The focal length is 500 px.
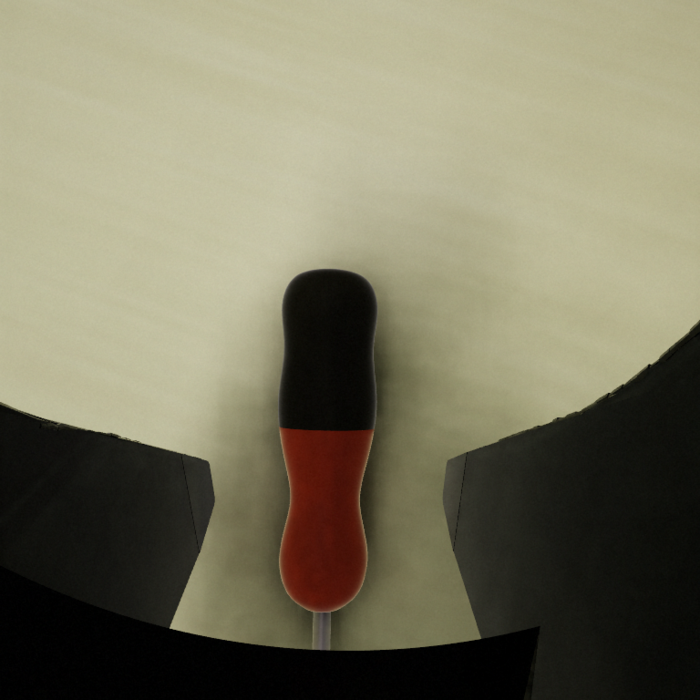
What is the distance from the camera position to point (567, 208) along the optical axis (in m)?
0.18

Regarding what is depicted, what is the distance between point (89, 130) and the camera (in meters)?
0.18

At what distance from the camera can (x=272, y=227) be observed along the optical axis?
0.18 m

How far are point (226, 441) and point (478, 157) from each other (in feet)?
0.44

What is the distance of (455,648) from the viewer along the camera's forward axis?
0.051 feet

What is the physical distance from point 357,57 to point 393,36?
0.02m

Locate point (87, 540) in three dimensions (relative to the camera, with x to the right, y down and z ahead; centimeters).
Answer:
(-3.2, 2.3, 6.2)

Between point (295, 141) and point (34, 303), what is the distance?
10.8 cm

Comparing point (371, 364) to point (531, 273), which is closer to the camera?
point (371, 364)

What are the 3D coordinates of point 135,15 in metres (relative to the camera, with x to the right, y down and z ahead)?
(-0.080, -0.126, 0.188)

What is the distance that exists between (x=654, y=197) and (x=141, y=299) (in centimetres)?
18.4

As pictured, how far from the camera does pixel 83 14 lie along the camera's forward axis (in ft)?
0.62

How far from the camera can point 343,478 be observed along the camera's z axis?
142mm

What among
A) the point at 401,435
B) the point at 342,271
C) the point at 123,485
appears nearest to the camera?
the point at 123,485

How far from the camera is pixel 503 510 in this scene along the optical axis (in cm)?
7.4

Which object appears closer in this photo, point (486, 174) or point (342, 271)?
point (342, 271)

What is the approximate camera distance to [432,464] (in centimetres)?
16.7
